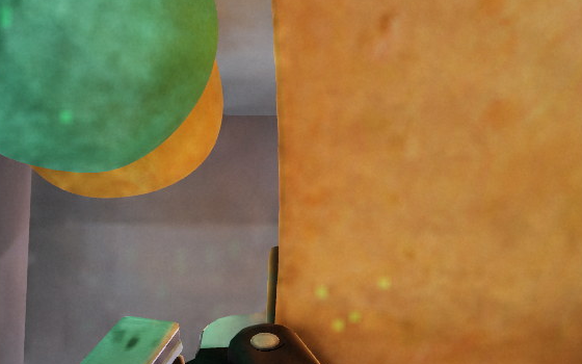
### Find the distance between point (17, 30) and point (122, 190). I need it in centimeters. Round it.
9

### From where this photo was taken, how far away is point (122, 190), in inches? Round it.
9

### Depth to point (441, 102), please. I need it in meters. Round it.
0.12

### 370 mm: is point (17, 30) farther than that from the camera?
no

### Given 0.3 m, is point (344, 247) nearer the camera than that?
yes

